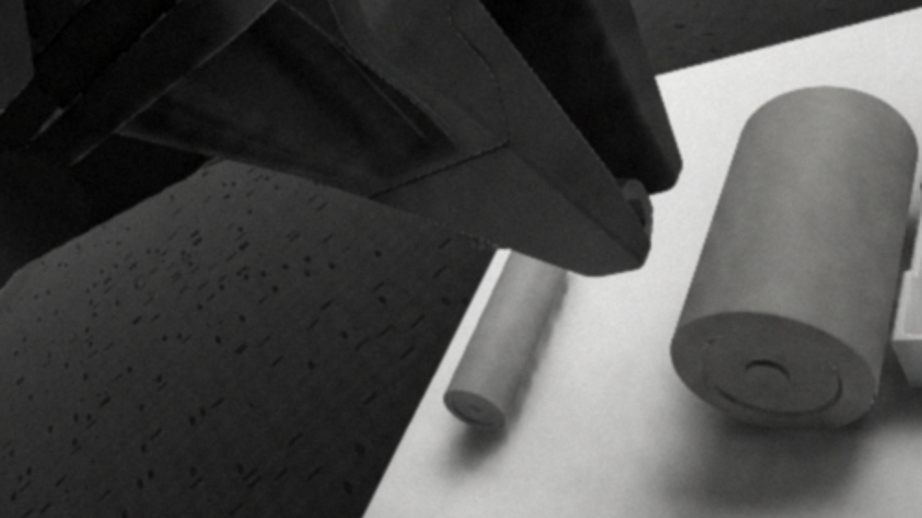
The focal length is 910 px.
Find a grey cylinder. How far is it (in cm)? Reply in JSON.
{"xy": [496, 336], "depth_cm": 20.8}
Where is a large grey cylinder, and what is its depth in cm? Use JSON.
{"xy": [815, 362], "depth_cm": 14.7}
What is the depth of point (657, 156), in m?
0.129
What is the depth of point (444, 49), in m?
0.096
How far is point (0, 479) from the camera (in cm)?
36.7
